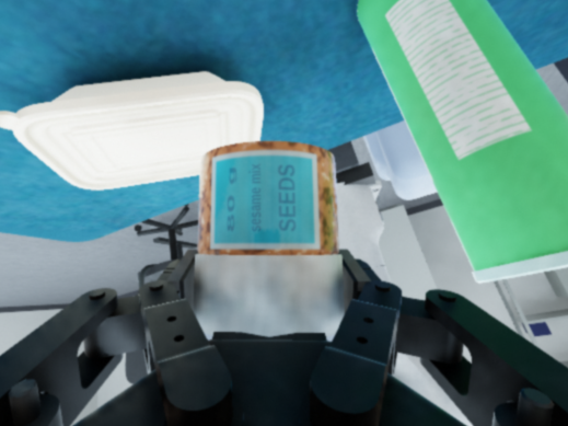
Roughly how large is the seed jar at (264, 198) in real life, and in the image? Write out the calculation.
Actual span: about 5.7 cm
Edges: (199, 198), (337, 198)
Span in pixels = 337 - 199 = 138 px
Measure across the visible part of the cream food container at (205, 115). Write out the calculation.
Actual span: about 18.5 cm
Edges: (23, 145), (262, 117)
Span in pixels = sqrt((262 - 23)^2 + (145 - 117)^2) = 241 px
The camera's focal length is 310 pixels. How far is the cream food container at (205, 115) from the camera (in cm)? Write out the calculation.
Distance = focal length * actual span / span in pixels = 310 * 18.5 / 241 = 23.8 cm
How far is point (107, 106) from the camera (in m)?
0.214
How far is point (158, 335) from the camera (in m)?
0.075
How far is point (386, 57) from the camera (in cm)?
20.2
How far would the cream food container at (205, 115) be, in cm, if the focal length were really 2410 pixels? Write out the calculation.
Distance = focal length * actual span / span in pixels = 2410 * 18.5 / 241 = 185.0 cm
